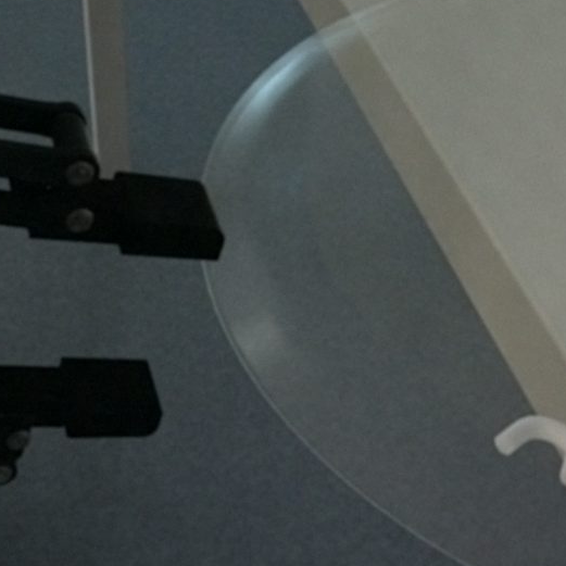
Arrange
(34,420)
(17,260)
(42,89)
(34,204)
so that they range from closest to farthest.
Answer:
(34,204)
(34,420)
(17,260)
(42,89)

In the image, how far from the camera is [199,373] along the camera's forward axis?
1.301 m

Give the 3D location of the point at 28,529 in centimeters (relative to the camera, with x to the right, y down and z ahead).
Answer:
(-23.0, 22.2, 114.7)

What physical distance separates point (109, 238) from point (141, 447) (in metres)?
1.006

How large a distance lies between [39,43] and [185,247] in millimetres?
1598

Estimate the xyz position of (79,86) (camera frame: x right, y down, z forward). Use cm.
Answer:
(-27.4, -26.5, 169.3)

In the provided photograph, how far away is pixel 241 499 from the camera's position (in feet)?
3.876

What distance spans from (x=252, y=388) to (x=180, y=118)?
49.0cm

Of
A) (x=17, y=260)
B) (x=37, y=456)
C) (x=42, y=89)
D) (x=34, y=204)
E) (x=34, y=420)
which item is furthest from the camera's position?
(x=42, y=89)

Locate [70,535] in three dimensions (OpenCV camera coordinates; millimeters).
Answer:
(-192, 227, 1145)

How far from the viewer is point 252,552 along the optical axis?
113.7 cm

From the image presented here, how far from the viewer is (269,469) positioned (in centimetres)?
120.9

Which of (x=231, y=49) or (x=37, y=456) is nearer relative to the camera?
(x=37, y=456)

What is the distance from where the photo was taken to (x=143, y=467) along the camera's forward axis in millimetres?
1205

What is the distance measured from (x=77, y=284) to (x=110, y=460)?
25.8cm

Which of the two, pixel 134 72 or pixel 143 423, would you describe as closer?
pixel 143 423

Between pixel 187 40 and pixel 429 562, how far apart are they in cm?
92.4

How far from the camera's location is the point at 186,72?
1728mm

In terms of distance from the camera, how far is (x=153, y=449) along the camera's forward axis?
4.012 ft

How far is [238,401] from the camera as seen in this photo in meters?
1.273

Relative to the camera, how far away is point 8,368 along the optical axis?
0.265 metres

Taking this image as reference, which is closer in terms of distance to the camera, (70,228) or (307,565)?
(70,228)

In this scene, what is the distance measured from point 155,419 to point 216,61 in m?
1.522
